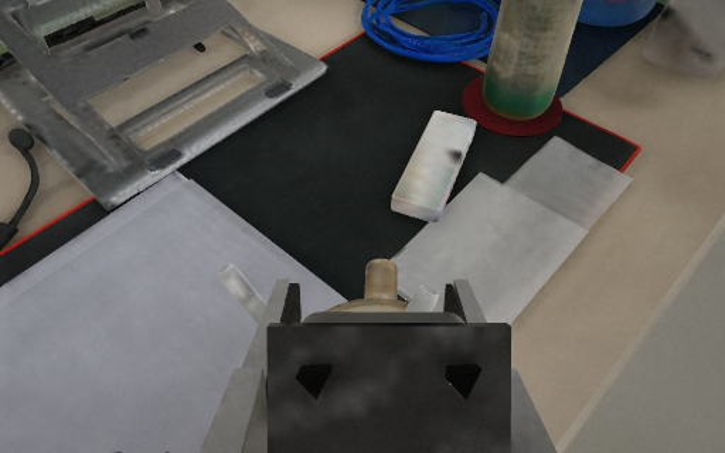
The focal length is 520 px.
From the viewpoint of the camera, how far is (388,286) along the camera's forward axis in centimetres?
24.5

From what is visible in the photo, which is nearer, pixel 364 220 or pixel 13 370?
pixel 13 370

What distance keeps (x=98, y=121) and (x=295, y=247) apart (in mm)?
189

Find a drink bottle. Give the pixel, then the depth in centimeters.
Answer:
(543, 44), 37.9 centimeters

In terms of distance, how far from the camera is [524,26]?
373 millimetres

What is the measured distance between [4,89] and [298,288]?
0.442 metres

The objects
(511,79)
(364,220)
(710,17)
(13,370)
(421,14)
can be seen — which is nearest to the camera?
(13,370)

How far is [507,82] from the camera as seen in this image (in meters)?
0.410

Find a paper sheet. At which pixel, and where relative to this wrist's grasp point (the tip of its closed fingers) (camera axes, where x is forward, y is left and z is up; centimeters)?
[145,200], offset (22.0, 16.3, 4.2)

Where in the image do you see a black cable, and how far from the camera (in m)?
(27,140), 0.417 m

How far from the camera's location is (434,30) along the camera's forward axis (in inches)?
20.80

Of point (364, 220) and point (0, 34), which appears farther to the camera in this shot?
point (0, 34)

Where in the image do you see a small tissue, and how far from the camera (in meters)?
[550,171], 0.403 meters

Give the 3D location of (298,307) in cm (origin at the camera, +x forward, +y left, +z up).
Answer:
(15.7, 1.9, -2.4)

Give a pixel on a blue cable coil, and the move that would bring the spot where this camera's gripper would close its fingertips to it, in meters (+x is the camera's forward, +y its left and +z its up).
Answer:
(469, 44), offset (0.334, -0.099, 0.196)

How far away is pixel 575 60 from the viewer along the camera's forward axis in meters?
0.497

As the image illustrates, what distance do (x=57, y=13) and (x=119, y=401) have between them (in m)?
0.355

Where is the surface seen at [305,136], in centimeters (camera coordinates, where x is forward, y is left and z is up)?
(42.9, 4.7, 7.4)

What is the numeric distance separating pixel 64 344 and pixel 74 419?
0.049m

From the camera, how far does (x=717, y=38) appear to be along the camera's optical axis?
45.2cm

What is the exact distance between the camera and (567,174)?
40.1 centimetres

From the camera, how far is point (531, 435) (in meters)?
0.100

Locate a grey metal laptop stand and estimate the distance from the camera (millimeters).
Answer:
[106, 61], 425 millimeters
